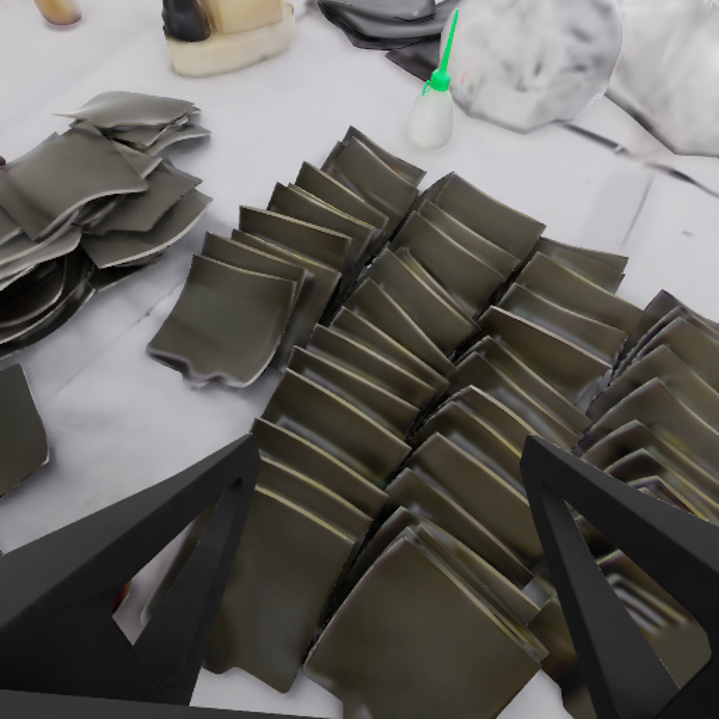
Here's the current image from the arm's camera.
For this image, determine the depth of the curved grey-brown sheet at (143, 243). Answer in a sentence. I'd say 365 mm.
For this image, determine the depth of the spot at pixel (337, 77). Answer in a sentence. I'd say 565 mm.
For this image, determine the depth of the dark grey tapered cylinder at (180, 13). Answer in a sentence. I'd say 488 mm.
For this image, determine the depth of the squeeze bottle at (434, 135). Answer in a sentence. I'd say 486 mm.
